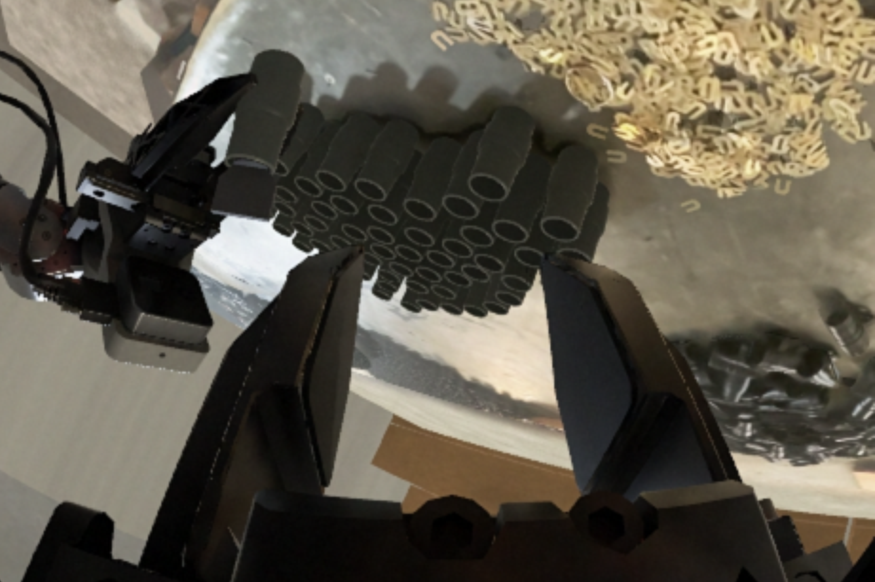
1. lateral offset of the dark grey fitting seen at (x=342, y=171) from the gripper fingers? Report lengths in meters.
left 0.055
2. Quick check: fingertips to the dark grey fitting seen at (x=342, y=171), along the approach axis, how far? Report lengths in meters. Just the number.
0.175
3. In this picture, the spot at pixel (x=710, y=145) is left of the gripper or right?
right
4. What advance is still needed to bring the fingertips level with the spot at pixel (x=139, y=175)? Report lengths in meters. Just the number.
0.091
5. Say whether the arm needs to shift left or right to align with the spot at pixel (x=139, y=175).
left
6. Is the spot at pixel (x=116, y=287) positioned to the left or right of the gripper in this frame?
left
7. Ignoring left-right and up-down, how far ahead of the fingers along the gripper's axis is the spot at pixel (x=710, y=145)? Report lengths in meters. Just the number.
0.102
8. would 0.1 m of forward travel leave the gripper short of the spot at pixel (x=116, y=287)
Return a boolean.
false
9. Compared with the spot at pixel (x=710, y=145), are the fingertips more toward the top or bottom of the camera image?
bottom
